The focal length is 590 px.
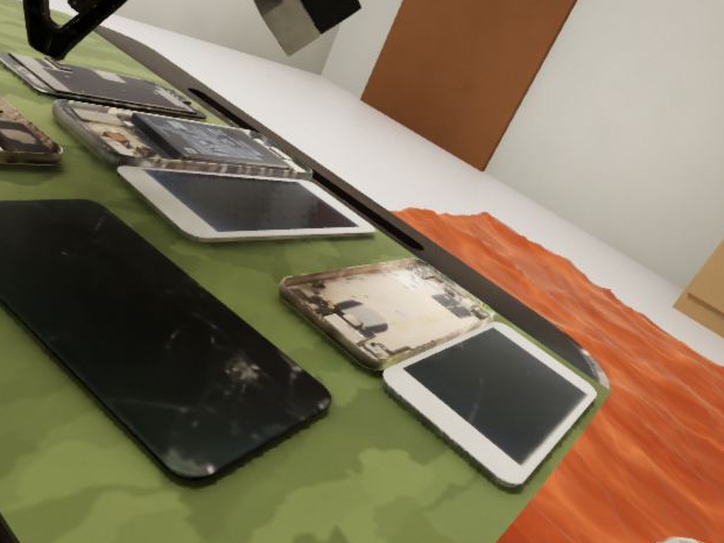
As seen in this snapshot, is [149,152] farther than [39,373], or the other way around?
[149,152]

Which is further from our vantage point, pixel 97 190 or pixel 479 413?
pixel 97 190

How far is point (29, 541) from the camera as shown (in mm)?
127

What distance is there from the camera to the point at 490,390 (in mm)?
270

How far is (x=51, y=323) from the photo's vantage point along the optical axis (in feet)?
0.61

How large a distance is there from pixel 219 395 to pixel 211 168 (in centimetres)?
20.7

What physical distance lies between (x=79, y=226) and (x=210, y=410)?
0.365 feet

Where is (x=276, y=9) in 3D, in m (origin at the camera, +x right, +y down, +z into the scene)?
(-0.041, -0.125, 0.288)

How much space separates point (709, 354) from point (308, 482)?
77.95 inches

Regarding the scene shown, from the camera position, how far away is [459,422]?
23.5cm

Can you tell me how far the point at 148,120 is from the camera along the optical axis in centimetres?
37.9

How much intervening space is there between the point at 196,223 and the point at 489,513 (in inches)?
7.44

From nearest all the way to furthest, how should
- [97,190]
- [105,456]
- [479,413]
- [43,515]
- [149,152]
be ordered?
[43,515] → [105,456] → [479,413] → [97,190] → [149,152]

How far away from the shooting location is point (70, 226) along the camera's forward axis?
0.24 metres

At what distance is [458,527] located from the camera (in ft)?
0.62

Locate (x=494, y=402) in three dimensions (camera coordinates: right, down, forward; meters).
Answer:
(0.060, 0.059, 0.262)

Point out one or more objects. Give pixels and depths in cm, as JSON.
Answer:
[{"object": "white phone", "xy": [222, 203], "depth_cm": 32.8}, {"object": "empty gold phone housing", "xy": [436, 309], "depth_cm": 33.3}, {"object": "black panel", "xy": [47, 272], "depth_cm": 20.7}, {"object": "open dark phone", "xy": [176, 135], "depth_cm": 37.7}, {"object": "white-framed phone screen", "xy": [496, 425], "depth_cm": 24.5}]

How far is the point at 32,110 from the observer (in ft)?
1.12
